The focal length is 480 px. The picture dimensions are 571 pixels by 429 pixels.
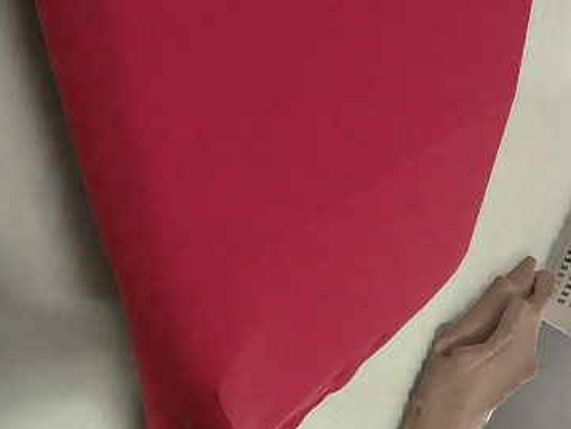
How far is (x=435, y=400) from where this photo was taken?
37.9 cm

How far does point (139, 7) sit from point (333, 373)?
162mm

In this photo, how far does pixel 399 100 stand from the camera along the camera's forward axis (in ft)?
0.50

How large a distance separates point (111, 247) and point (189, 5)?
0.05 metres

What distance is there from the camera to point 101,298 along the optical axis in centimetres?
12.4

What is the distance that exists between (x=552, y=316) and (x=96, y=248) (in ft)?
2.21

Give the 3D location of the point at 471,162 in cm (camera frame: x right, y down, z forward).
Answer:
(8.1, -2.2, 22.6)

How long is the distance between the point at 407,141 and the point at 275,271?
2.71 inches

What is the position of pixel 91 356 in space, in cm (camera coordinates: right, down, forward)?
(-5.4, 4.0, 12.7)

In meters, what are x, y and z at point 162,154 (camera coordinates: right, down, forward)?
(-0.023, -0.011, 0.088)

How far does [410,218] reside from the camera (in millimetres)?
194

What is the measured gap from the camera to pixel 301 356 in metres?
0.16

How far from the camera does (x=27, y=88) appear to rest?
0.09 meters

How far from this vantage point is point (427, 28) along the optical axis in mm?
154

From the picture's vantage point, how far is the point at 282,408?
0.17m

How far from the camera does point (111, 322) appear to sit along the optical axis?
0.13 meters
